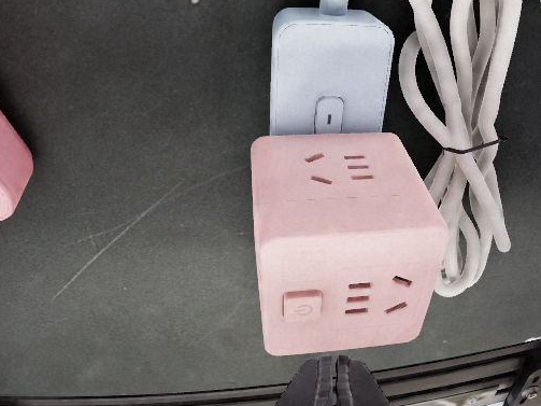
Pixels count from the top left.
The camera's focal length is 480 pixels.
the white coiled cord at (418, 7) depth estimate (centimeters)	16.5
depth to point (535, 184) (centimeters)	24.3
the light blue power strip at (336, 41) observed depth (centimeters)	16.3
